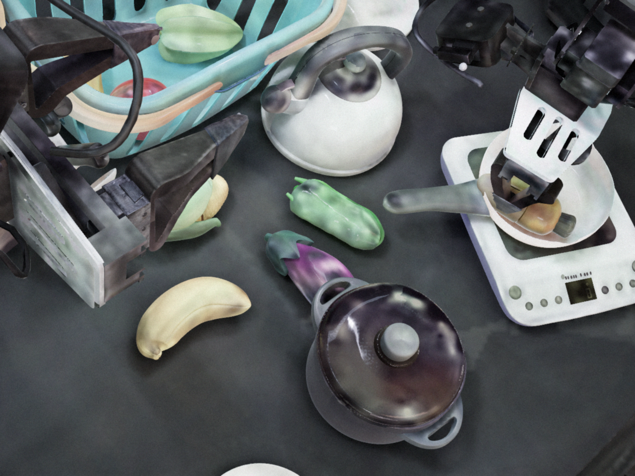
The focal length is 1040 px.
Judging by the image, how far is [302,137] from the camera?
873mm

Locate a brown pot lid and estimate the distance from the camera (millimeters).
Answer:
(378, 374), 747 millimeters

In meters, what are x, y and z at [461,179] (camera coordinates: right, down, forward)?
(0.124, -0.051, 0.897)

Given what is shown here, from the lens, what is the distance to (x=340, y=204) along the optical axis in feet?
2.80

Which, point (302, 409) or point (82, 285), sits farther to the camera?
point (302, 409)

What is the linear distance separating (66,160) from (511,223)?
504 millimetres

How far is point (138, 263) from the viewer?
471mm

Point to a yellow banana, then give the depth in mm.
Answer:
(211, 299), 783 mm

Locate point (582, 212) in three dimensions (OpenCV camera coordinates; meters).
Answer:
(0.228, -0.022, 0.898)

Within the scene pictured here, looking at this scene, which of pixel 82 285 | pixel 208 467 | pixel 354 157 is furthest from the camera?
pixel 354 157

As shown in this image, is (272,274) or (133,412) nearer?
(133,412)

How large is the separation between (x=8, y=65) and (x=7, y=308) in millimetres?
421

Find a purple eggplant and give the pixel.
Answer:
(289,257)

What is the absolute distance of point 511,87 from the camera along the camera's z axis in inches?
39.75

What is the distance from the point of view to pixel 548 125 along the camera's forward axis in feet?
2.50

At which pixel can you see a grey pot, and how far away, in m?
(363, 431), 0.761 m

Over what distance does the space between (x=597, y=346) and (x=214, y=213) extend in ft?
1.13

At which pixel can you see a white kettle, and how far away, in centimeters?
[296, 90], 85.1 centimeters

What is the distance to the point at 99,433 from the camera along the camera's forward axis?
29.35 inches

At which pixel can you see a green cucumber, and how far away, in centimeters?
(313, 201), 85.2 centimeters

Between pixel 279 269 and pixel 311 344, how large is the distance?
6.5 cm

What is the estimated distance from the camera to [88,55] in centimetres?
53.6

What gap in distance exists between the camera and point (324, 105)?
862 millimetres
